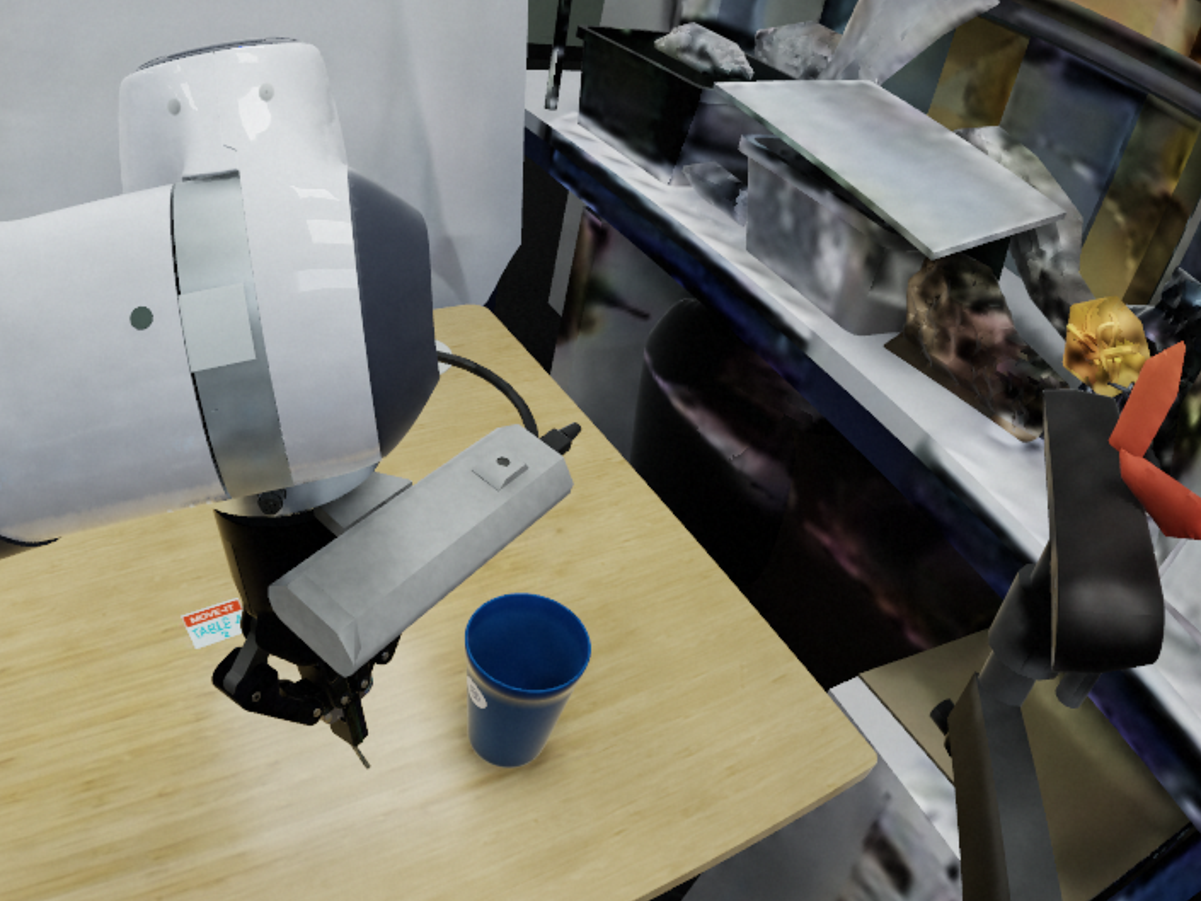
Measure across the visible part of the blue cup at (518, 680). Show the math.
Actual size ≈ 7.6 cm
Opposite edges: (467, 680), (579, 680)
Size in pixels = 579 - 467 = 112 px
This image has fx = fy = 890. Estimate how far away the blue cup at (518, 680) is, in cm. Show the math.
Distance from the camera = focal length · actual size / size in pixels = 890 · 7.6 / 112 = 60.4 cm
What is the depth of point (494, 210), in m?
1.445
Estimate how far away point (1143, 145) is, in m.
1.036
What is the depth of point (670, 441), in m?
1.275
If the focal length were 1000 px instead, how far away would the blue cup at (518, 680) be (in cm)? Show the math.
Distance from the camera = focal length · actual size / size in pixels = 1000 · 7.6 / 112 = 67.9 cm
